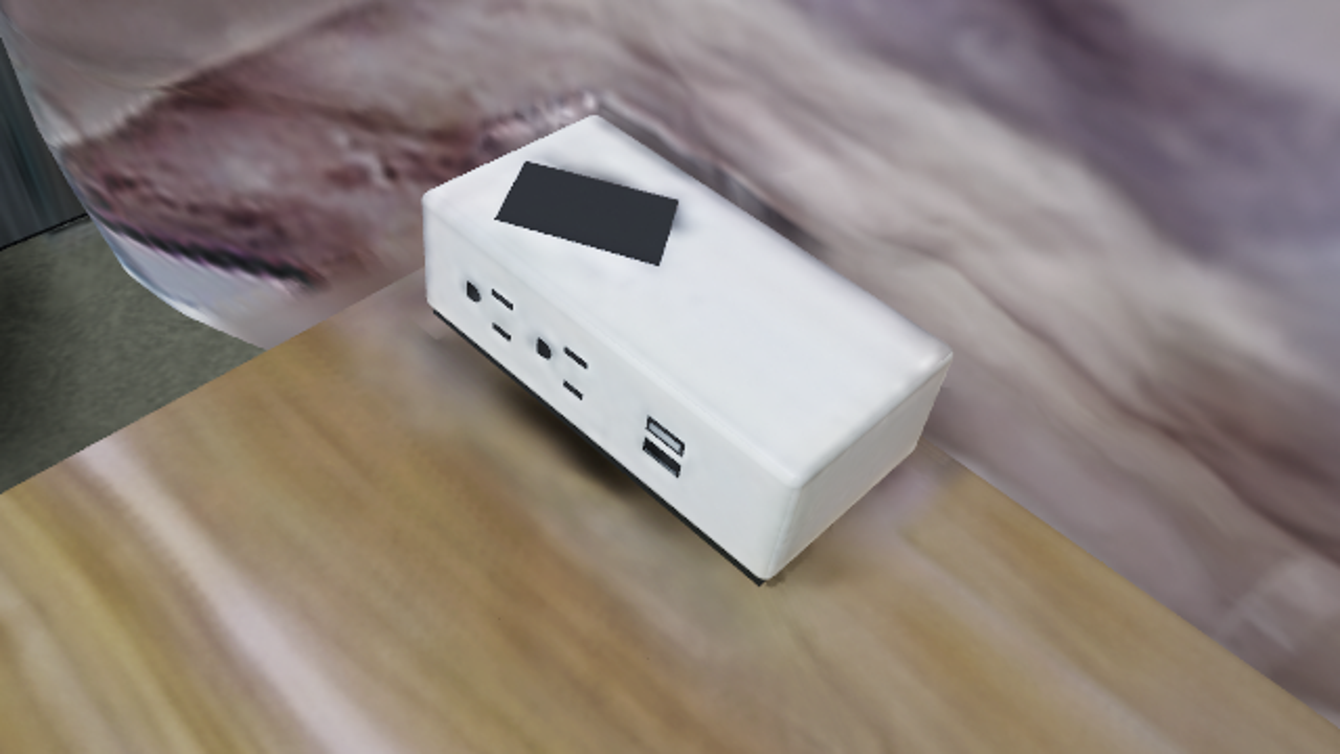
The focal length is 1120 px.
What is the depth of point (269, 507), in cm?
29.5
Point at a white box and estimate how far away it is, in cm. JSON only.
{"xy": [769, 371], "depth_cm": 28.2}
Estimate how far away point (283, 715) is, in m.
0.26
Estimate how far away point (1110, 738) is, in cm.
27.5
